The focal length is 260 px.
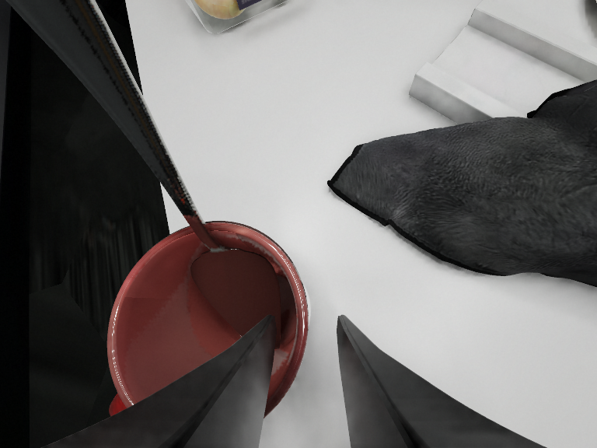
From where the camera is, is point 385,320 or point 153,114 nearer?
point 385,320

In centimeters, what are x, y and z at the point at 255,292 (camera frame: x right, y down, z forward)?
(-2.6, 4.2, 16.1)

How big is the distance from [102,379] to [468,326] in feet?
4.058

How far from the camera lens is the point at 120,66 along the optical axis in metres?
0.074

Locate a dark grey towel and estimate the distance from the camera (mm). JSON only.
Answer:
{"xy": [591, 168], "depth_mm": 167}

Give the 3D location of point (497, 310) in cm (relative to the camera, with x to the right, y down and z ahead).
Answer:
(15.1, 6.5, 19.1)

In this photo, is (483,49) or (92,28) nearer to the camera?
(92,28)

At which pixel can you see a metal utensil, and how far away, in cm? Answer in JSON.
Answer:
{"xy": [251, 281], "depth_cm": 15.4}

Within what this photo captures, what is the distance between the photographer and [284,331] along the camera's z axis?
8.01 inches

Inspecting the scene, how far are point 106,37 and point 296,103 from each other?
216 mm

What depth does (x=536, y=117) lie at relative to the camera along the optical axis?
192mm

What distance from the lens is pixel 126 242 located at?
111.0cm

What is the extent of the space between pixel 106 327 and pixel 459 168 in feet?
4.119

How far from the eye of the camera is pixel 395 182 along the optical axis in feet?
0.711

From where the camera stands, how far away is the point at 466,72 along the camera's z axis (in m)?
0.238

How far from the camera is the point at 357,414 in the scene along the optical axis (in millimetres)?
67

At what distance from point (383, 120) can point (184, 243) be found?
21.0 cm

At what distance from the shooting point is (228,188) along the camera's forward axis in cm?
25.1

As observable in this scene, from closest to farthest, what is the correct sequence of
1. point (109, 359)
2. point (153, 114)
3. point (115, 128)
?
1. point (109, 359)
2. point (153, 114)
3. point (115, 128)
